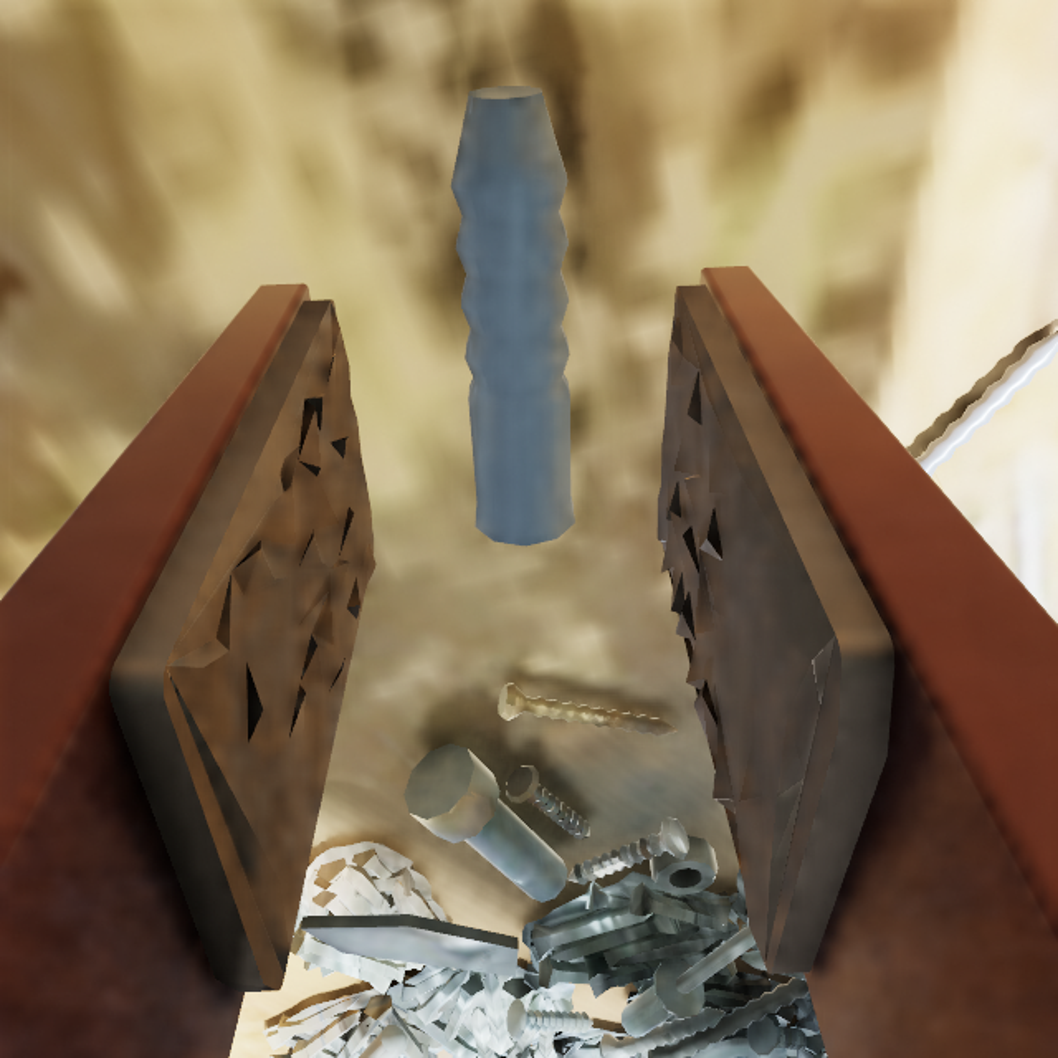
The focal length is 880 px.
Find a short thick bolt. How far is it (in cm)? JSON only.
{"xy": [478, 817], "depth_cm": 11.4}
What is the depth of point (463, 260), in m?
0.074
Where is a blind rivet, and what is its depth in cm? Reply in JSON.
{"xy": [681, 981], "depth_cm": 13.7}
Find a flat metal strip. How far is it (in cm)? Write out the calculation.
Pixel: (371, 934)
Edges: (301, 923), (517, 953)
Apparent size = sqrt((517 - 301)^2 + (953 - 923)^2) = 218 px
Real size: about 3.4 cm
Depth = focal length * real size / apparent size = 880 * 3.4 / 218 = 13.7 cm
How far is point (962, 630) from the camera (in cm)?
3.1
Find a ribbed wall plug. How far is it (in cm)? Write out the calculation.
Pixel: (496, 223)
Edges: (506, 86), (518, 545)
Apparent size = sqrt((518 - 506)^2 + (545 - 86)^2) = 459 px
Real size: about 4.0 cm
Depth = focal length * real size / apparent size = 880 * 4.0 / 459 = 7.7 cm
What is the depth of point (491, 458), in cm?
8.3
